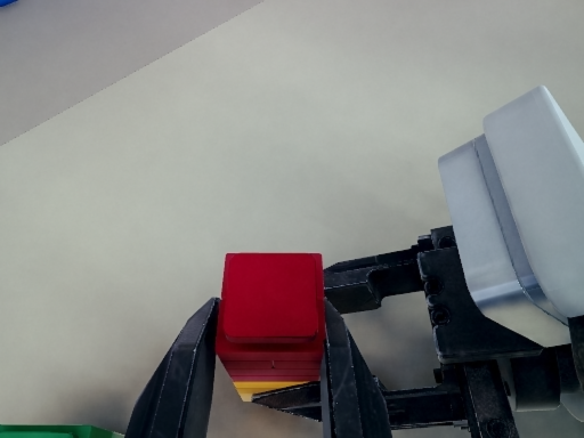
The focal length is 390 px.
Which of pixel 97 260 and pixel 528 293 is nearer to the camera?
pixel 528 293

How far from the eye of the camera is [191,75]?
0.996 feet

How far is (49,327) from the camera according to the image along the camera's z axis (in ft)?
0.619

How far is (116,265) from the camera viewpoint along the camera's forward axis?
0.685 ft

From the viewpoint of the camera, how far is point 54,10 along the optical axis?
1.150 feet

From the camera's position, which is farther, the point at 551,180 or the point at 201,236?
the point at 201,236

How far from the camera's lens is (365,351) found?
0.185 m

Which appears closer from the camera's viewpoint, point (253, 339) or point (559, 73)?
point (253, 339)

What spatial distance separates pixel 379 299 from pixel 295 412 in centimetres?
5.9

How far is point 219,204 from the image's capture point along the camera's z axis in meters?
0.233

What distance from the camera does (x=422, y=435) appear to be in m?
0.165

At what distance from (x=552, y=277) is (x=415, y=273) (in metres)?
0.092

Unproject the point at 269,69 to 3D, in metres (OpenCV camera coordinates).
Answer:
(-0.018, -0.121, 0.310)

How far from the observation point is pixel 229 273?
0.382ft

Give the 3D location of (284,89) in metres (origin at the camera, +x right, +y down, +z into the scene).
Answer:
(-0.006, -0.099, 0.296)

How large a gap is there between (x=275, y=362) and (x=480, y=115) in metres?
0.249

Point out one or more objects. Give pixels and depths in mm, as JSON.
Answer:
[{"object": "yellow cube", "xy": [246, 387], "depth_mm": 146}, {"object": "red cube", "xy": [286, 307], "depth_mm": 110}]

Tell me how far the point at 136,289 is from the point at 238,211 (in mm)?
71
